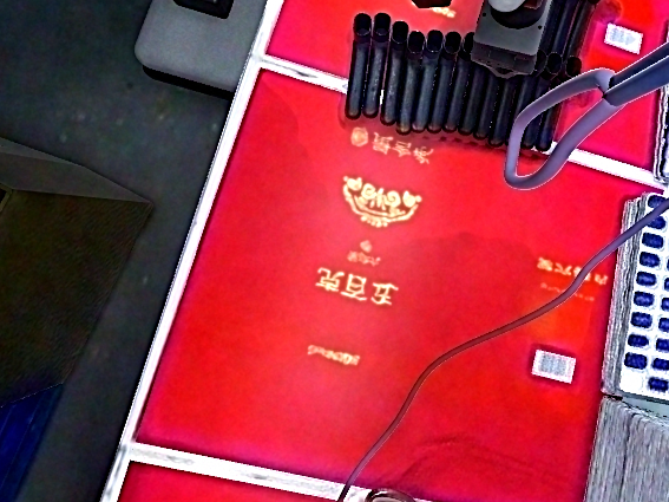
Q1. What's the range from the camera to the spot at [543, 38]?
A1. Looks like 59.2 cm.

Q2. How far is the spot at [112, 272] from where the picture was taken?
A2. The spot at [112, 272] sits about 136.8 cm away.

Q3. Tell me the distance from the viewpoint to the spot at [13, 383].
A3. Estimated at 121.4 cm.

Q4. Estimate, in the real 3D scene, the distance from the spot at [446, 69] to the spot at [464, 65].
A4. Roughly 2.6 cm in a straight line.

